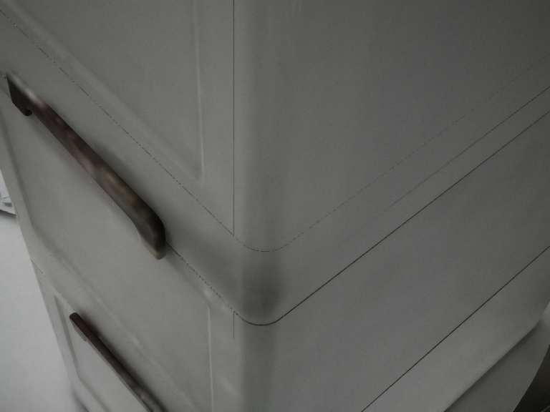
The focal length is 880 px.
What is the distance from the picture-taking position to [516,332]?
0.978 m

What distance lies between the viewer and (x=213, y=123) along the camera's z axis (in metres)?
0.337

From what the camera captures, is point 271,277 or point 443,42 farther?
point 271,277

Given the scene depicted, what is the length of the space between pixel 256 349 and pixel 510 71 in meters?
0.188

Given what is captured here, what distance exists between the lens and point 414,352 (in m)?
0.680

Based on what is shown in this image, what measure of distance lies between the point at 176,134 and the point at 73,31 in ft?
0.249

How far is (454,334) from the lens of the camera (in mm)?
743

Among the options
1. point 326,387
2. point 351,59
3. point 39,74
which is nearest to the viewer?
point 351,59

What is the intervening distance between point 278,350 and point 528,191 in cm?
24.3

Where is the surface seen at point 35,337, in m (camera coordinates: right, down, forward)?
(-0.275, 0.152, 1.011)

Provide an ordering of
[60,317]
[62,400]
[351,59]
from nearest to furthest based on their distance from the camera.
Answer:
[351,59]
[60,317]
[62,400]

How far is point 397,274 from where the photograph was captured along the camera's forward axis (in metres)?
0.518

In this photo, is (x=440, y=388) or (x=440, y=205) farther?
(x=440, y=388)

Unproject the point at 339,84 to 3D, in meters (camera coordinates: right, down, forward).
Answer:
(0.023, -0.044, 0.321)

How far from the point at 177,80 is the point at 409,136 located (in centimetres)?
11.3

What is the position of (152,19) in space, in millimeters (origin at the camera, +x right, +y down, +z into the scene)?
(-46, -71, 335)

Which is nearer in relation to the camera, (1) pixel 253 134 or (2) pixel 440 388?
(1) pixel 253 134

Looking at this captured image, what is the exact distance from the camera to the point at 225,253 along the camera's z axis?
0.400 meters

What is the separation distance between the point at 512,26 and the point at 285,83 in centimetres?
15.2

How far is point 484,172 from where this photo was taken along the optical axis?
1.673 feet

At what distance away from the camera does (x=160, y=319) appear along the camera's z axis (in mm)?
553

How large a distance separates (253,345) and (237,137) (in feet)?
0.500

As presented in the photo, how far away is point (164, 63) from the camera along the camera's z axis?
348 millimetres
